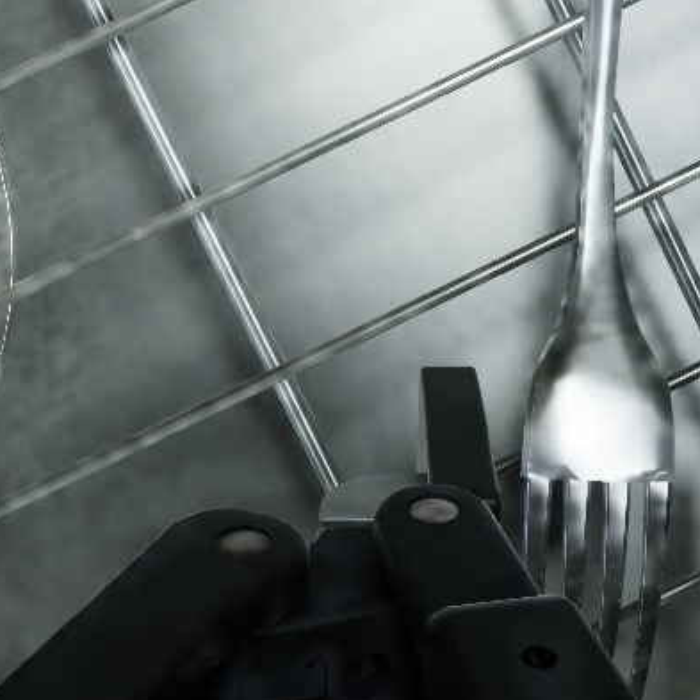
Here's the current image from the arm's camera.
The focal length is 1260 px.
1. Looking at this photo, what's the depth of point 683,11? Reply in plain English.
From where the picture was taken, point 683,11 is about 19.4 cm away.
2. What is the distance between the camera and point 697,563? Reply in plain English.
The estimated depth of point 697,563 from the camera is 20.1 cm.
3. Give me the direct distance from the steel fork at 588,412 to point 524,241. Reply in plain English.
Measured in 3D, the distance from the steel fork at 588,412 to point 524,241 is 4.2 cm.
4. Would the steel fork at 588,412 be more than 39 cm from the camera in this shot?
nope
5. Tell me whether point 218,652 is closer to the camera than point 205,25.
yep
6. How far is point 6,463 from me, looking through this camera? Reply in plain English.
The camera sees point 6,463 at a depth of 20.9 cm.
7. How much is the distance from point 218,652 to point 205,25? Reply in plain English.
A straight line from point 218,652 to point 205,25 would be 12.2 cm long.
